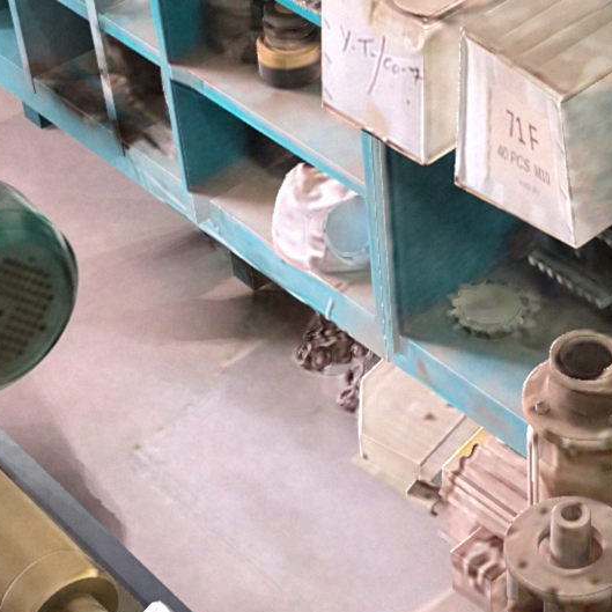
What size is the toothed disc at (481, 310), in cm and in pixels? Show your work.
Physical size: about 9.1 cm
Opposite edges: (452, 314), (523, 306)
Size in the image = sqrt((523 - 452)^2 + (314 - 306)^2) = 71 px
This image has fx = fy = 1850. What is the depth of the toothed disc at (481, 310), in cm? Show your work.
Depth = focal length * physical size / size in the image = 1850 * 9.1 / 71 = 237.1 cm
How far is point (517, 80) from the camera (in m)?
1.68
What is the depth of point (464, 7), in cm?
179.7
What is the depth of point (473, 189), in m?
1.82
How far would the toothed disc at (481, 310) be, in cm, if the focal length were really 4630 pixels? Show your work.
Depth = focal length * physical size / size in the image = 4630 * 9.1 / 71 = 593.4 cm
